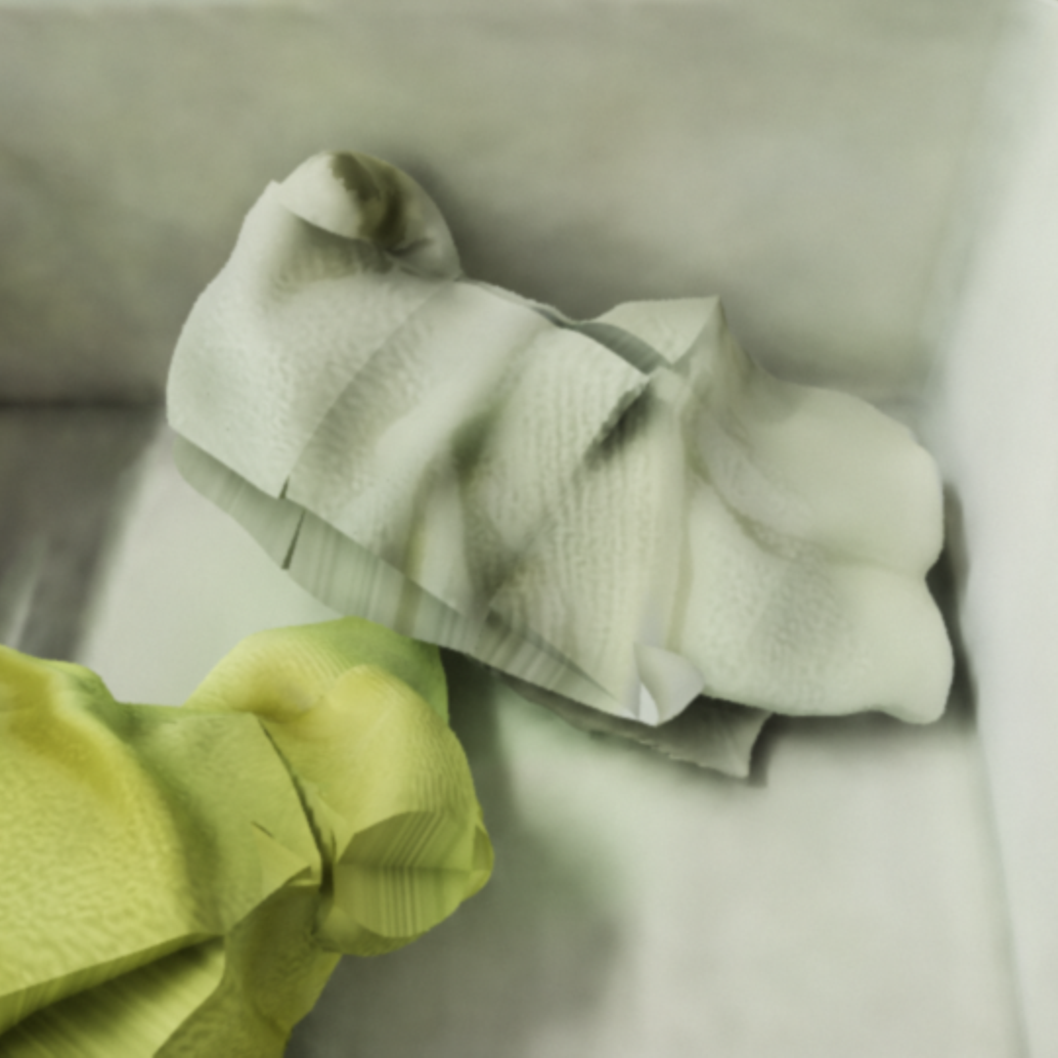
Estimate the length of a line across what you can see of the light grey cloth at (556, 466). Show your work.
Actual size: about 24.1 cm
Edge pixels: (201, 293), (952, 659)
Size in pixels = sqrt((952 - 201)^2 + (659 - 293)^2) = 835 px
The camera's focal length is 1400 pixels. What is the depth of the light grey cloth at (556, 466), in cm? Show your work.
Depth = focal length * actual size / size in pixels = 1400 * 24.1 / 835 = 40.4 cm
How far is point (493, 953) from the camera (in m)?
0.39
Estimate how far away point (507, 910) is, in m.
0.39
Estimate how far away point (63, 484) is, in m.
0.48
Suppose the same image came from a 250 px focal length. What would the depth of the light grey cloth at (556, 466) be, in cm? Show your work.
Depth = focal length * actual size / size in pixels = 250 * 24.1 / 835 = 7.2 cm
